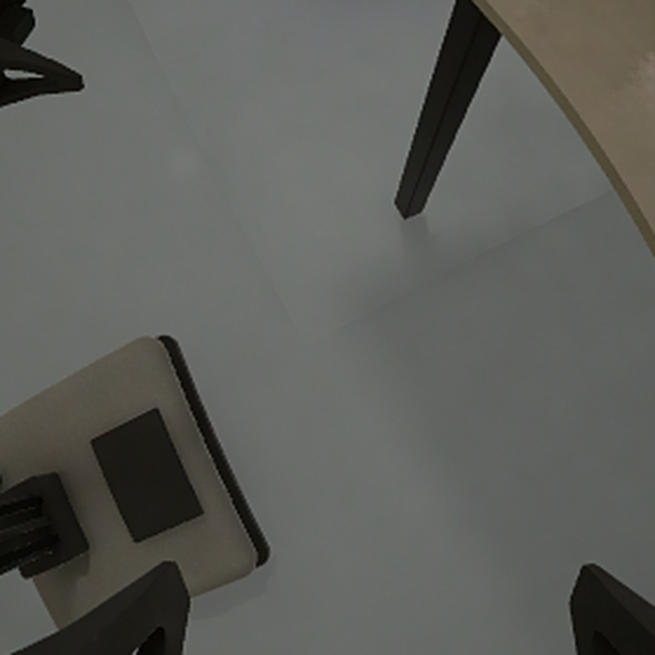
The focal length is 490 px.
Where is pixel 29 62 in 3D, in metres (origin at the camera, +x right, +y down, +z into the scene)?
(-0.162, -0.144, 0.203)

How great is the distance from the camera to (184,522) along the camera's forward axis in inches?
29.99

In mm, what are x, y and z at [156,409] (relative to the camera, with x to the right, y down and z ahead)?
(-296, 134, 796)

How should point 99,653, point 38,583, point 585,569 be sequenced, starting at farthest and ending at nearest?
point 38,583, point 585,569, point 99,653

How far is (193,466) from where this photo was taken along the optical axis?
2.588 ft

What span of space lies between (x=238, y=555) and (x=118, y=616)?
77.7 centimetres

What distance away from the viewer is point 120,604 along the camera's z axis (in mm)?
74

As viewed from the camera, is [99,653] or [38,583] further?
[38,583]

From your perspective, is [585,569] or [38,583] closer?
[585,569]

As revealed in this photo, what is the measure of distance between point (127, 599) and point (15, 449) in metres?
0.931

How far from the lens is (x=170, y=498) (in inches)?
30.22

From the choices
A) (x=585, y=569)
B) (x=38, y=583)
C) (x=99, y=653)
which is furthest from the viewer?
(x=38, y=583)

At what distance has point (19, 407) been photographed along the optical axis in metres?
0.816

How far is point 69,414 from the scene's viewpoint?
0.803m

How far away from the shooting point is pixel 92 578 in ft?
2.454

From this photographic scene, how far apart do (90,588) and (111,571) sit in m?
0.064

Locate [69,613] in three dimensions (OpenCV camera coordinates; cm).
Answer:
(-51.7, 52.4, 73.4)

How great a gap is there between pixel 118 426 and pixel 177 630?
78.5 cm

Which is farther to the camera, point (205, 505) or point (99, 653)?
point (205, 505)

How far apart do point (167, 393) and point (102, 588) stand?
38.9 centimetres

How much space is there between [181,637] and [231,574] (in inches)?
29.94

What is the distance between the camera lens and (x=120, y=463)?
0.779m

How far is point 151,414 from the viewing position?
0.794 meters
